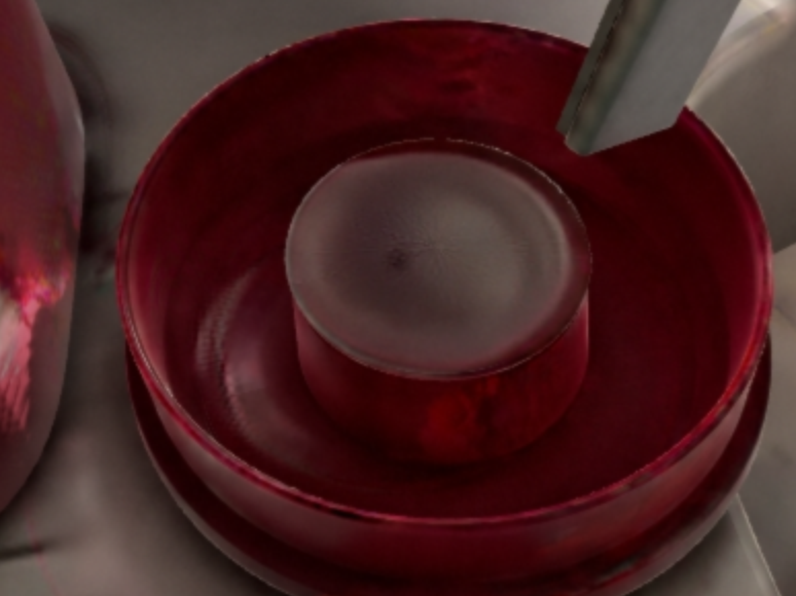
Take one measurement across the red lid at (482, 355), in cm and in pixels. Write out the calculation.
Actual size ≈ 13.6 cm
Edge pixels: (214, 87), (683, 556)
Size in pixels = √((683 - 214)² + (556 - 87)²) = 663 px
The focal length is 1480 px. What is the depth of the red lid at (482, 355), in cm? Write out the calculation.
Depth = focal length · actual size / size in pixels = 1480 · 13.6 / 663 = 30.4 cm
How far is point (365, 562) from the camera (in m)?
0.263
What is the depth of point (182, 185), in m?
0.321
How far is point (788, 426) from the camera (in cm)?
40.2
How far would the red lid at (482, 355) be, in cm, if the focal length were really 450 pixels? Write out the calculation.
Depth = focal length · actual size / size in pixels = 450 · 13.6 / 663 = 9.2 cm
